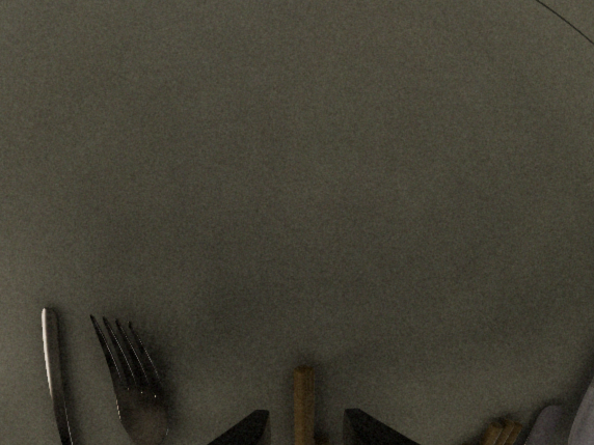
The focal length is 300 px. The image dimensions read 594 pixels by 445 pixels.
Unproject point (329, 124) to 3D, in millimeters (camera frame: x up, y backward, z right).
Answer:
(33, -97, 11)

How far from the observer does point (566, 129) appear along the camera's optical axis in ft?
0.32

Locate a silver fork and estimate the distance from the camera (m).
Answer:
(144, 429), 0.085 m

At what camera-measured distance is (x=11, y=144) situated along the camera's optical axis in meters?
0.10

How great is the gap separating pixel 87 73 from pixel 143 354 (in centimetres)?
12.3

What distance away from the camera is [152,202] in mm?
96

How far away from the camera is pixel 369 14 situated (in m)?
0.10

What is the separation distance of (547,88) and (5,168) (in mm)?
277

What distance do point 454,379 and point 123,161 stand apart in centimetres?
15.1

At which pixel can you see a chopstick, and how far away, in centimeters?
(305, 401), 8.4 centimeters

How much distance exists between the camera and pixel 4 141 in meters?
0.10

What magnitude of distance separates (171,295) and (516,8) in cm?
22.2

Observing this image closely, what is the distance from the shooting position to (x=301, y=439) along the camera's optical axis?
0.08 m

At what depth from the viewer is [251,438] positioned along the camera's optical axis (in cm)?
5.1

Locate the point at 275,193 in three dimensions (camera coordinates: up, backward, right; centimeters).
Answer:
(0.9, -9.6, -0.7)

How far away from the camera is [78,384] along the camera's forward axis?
9.1cm
